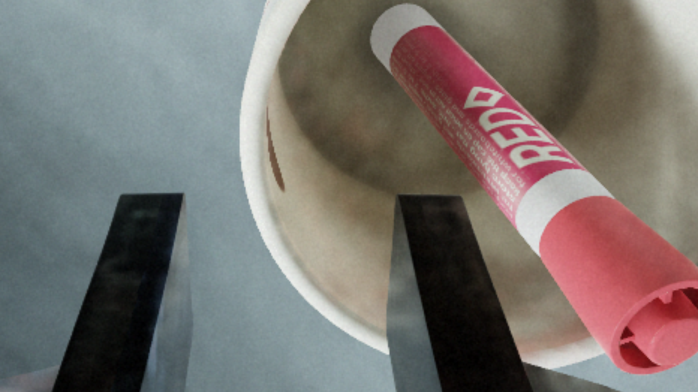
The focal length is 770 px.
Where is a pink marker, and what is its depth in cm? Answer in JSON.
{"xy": [499, 135], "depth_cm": 15.4}
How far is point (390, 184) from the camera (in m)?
0.230
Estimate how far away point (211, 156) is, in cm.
23.7
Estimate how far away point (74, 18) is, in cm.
22.8
